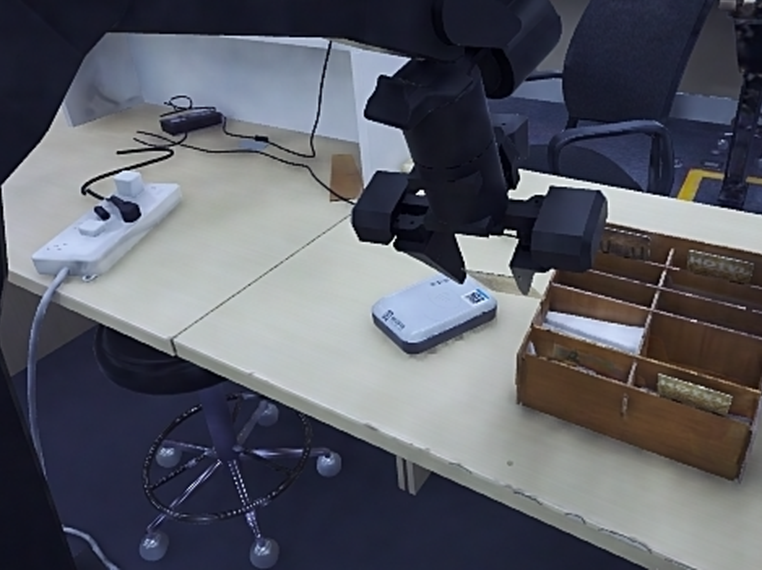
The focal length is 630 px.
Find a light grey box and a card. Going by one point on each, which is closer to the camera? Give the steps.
Light grey box: at (434, 302), depth: about 71.5 cm
Card: at (608, 241), depth: about 61.2 cm
Compare the depths: 61.2 < 71.5
Closer: card
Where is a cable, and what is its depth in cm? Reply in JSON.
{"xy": [31, 380], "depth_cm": 97.3}
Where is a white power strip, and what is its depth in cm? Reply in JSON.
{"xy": [121, 223], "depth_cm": 90.4}
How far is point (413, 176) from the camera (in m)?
0.418
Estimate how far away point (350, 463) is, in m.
1.469
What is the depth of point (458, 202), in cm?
42.0
